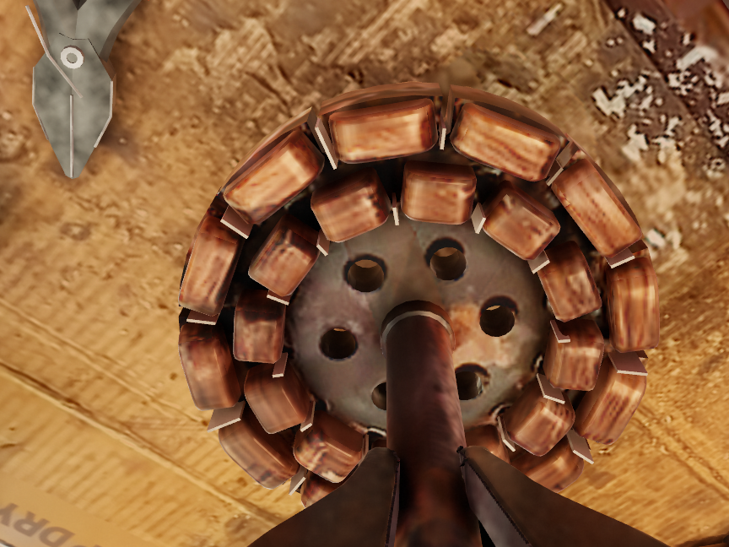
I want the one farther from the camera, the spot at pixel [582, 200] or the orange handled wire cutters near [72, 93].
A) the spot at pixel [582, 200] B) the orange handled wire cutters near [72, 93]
B
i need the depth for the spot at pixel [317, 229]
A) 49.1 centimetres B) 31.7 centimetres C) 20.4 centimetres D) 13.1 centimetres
C
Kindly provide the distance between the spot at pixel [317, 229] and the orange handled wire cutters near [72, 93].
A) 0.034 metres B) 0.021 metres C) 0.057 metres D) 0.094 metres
D
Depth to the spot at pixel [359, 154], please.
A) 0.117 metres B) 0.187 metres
B
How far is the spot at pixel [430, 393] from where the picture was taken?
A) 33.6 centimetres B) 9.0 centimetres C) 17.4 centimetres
C
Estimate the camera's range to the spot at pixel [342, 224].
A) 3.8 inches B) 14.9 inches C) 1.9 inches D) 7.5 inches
D
